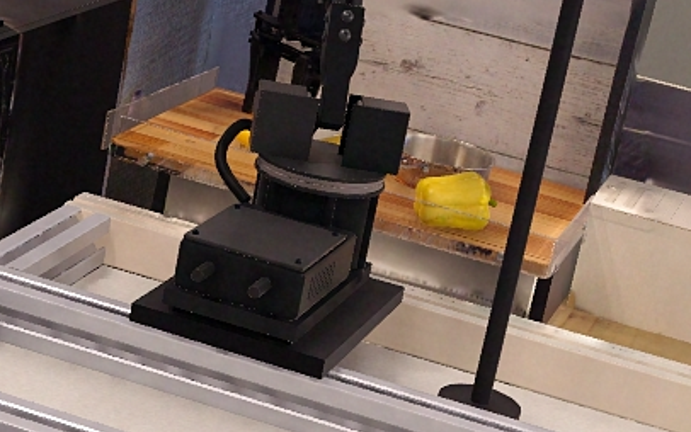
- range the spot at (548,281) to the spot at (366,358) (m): 0.28
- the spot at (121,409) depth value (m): 1.34
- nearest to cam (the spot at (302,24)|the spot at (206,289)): spot at (206,289)
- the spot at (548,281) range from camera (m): 1.74
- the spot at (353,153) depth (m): 1.45
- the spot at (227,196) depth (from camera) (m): 1.77
